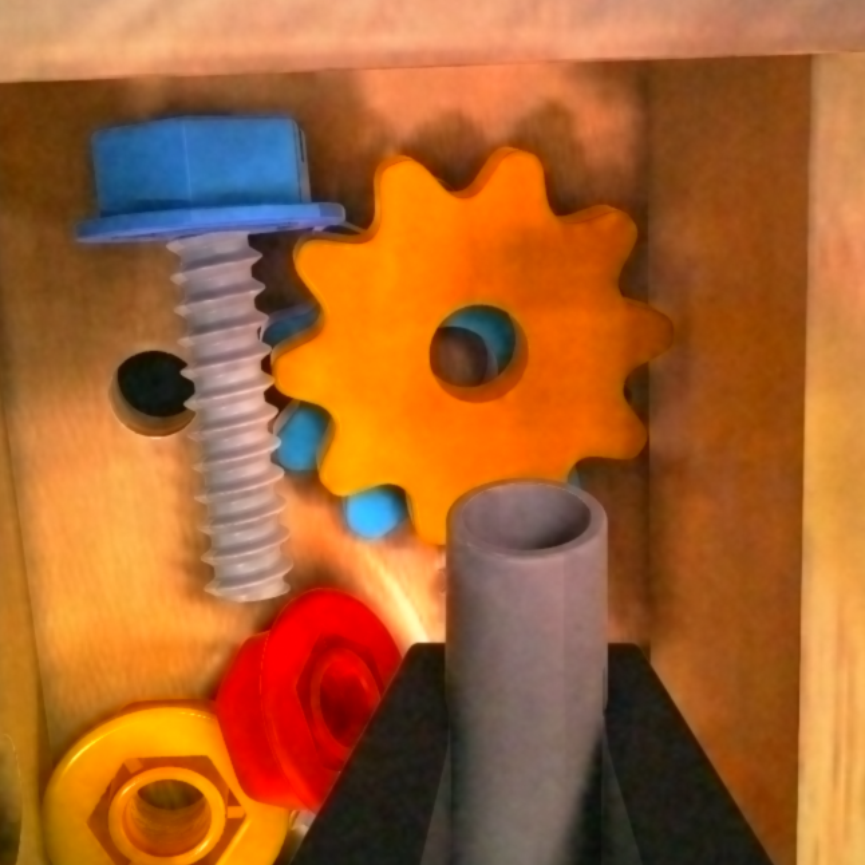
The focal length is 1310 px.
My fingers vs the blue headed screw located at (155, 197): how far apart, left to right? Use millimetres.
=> Estimate: 41 mm to the left.
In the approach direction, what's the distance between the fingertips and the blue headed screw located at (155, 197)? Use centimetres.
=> Approximately 5.0 cm.
